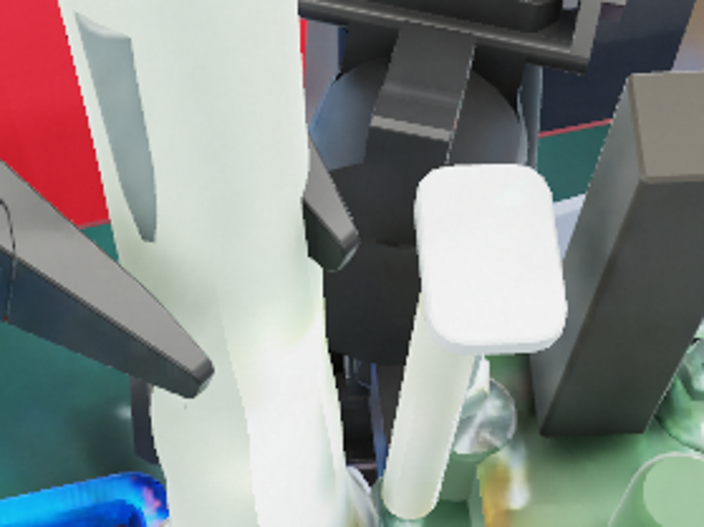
Operator: For this image, determine the depth of the pale green column @ (182, 129). (Unit: metres) Just the number.
Robot: 0.286
Operator: What depth does the camera see the surface at (276, 303) at in metres? Just the number.
Robot: 0.326
Operator: Determine the distance from the surface at (165, 152) to the pale green column @ (182, 129). (Unit: metres) Just the number.
Robot: 0.006
Operator: Given 0.59 metres, is the surface at (36, 218) nearer the camera than that? (yes/no)
Robot: yes
Operator: hey which is further back, the surface at (119, 402) or the surface at (377, 51)
Robot: surface at (119, 402)
